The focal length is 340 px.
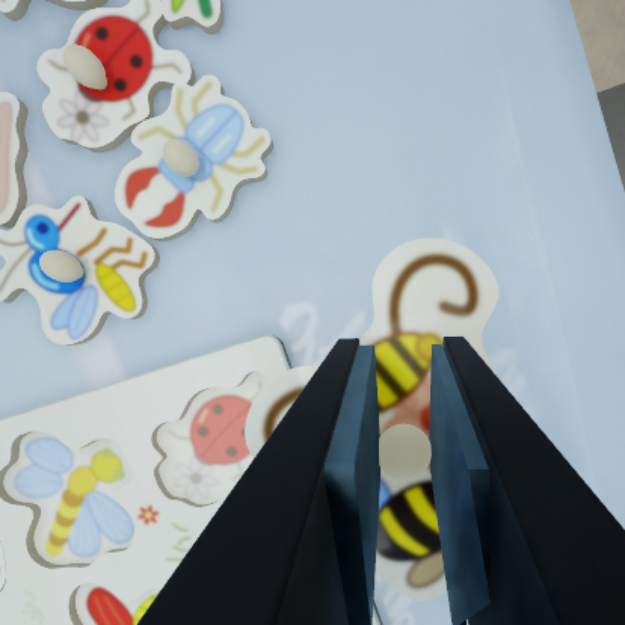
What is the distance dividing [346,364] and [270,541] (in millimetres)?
34

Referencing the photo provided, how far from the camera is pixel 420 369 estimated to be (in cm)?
7.4

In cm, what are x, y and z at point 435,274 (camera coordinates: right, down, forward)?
(2.9, -0.7, 7.7)

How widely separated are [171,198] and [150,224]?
0.56 inches

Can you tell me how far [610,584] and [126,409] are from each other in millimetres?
186

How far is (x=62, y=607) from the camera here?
159 mm

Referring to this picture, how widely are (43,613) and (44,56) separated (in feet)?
0.780

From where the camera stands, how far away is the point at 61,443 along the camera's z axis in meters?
0.178

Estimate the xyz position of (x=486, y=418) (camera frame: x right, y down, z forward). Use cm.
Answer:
(2.0, 1.2, 3.3)

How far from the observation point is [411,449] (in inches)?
2.35

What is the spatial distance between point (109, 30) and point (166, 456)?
176 millimetres

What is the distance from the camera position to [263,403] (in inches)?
3.20

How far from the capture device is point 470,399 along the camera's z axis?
0.124 feet

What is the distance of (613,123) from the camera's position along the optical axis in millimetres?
449

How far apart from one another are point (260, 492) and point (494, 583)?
0.024 meters

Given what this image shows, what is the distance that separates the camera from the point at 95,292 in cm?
18.7

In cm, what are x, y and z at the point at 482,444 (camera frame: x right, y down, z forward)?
(1.8, 1.4, 3.0)

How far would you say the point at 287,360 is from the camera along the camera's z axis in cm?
15.9
